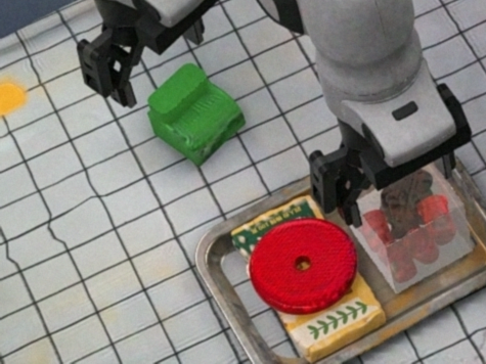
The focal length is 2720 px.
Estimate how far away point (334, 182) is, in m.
2.31
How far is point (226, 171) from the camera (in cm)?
253.4
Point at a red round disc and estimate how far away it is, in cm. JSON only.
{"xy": [307, 291], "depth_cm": 240.0}
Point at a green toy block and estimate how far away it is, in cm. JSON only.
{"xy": [178, 102], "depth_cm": 251.9}
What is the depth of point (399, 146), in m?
2.20
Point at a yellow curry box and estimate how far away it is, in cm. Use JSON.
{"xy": [345, 326], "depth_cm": 238.9}
